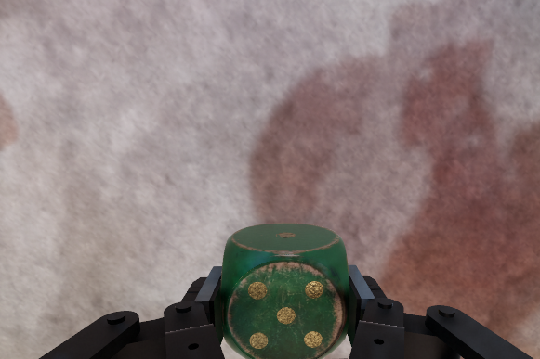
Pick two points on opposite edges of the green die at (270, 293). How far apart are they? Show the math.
True span ≈ 4.8 cm
Edge pixels: (220, 293), (349, 293)
Span in the image = 349 - 220 = 129 px
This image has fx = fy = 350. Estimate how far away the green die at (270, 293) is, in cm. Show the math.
Depth = focal length * true span / span in the image = 350 * 4.8 / 129 = 13.0 cm
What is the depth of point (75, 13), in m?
0.18
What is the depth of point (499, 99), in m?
0.21
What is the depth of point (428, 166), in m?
0.22
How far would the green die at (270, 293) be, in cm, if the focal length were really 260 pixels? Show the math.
Depth = focal length * true span / span in the image = 260 * 4.8 / 129 = 9.7 cm
